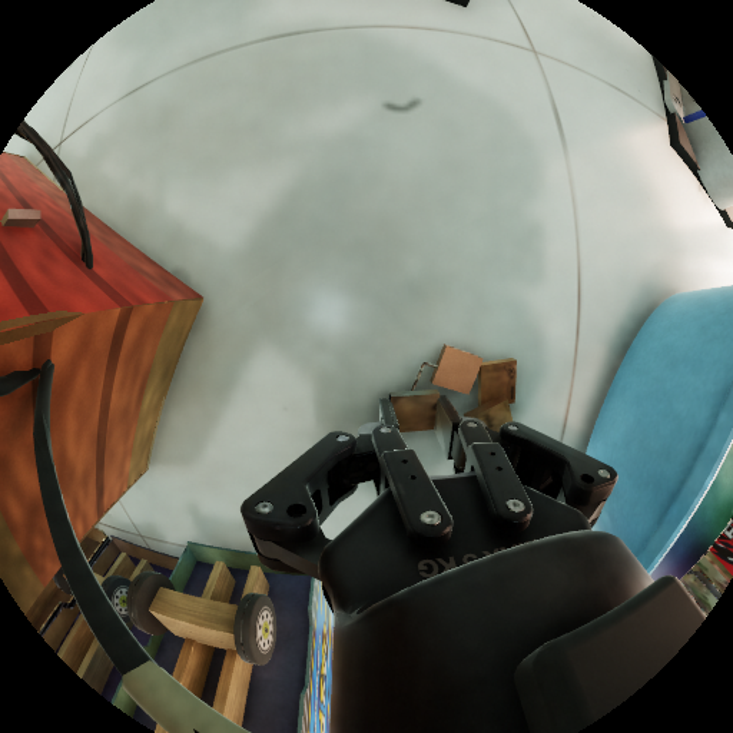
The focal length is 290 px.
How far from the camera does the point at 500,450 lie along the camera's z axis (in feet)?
0.313

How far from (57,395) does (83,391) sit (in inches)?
0.61

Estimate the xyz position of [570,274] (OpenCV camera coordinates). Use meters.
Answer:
(0.131, -0.059, 0.149)

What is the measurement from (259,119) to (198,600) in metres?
0.297

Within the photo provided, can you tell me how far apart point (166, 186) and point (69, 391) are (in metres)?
0.136

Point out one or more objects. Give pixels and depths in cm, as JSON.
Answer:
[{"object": "brown square block", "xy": [413, 415], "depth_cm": 16.2}]

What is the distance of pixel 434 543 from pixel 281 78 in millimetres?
235

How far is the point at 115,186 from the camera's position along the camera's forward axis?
121 millimetres

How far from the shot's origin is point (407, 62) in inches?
4.25

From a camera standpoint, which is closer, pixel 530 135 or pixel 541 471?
pixel 541 471

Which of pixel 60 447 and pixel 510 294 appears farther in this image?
pixel 510 294

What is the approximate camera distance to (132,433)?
13.4 centimetres

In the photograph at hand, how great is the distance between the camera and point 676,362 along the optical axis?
10.5 centimetres

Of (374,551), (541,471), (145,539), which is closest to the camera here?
(374,551)

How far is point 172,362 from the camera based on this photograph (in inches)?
5.94

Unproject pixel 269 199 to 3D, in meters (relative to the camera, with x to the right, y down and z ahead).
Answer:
(-0.053, -0.091, 0.135)

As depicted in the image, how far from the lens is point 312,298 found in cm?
15.2

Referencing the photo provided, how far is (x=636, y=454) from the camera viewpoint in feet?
0.392
